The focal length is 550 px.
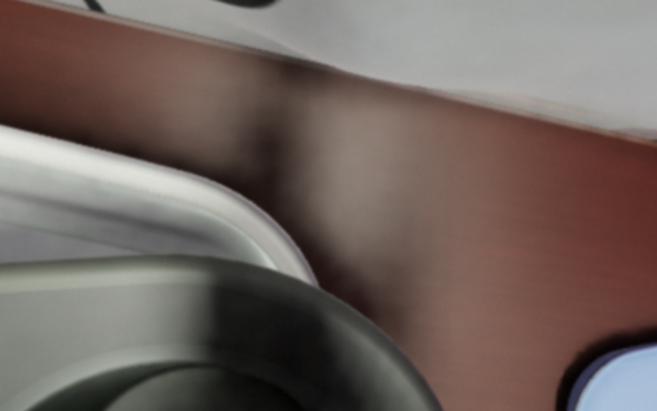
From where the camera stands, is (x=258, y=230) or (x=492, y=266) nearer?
(x=258, y=230)

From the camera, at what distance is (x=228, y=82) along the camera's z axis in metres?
0.22

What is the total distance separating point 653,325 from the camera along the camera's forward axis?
0.24 meters

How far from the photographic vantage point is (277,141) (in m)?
0.22

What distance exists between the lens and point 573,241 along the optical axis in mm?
234

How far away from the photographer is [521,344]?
23.5 centimetres

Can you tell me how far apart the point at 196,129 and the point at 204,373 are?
5.04 inches

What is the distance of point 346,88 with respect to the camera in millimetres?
223

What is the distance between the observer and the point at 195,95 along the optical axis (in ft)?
0.72

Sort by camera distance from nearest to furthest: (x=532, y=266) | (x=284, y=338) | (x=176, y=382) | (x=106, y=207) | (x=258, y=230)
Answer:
(x=284, y=338), (x=176, y=382), (x=258, y=230), (x=106, y=207), (x=532, y=266)

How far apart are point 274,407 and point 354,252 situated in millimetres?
119

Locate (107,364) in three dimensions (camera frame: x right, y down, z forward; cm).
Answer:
(-3.2, 2.4, 8.5)

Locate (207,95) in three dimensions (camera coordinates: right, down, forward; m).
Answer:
(-0.045, -0.042, 0.220)

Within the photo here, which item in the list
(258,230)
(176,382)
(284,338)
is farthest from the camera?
(258,230)

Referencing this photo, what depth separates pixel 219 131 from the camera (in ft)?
0.72

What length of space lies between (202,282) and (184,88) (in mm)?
150

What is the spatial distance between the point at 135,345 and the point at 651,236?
0.23 meters

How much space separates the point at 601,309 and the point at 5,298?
0.23m

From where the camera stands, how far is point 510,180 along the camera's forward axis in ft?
0.76

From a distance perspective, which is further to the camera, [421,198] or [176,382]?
[421,198]

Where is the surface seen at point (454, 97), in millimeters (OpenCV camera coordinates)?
(53, -45, 226)

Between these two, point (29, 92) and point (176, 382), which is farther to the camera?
point (29, 92)

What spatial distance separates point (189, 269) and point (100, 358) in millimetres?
18
